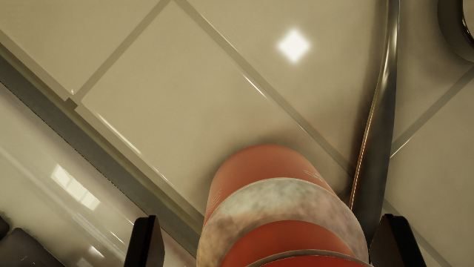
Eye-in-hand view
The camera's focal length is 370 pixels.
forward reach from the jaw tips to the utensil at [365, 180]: 2.3 cm
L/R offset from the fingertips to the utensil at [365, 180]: 4.1 cm right
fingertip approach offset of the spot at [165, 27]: 6.2 cm
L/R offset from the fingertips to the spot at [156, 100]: 4.2 cm left
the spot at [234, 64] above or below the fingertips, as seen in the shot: above
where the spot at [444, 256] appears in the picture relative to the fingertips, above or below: below
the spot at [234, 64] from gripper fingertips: 6.1 cm
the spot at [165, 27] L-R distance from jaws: 3.8 cm left
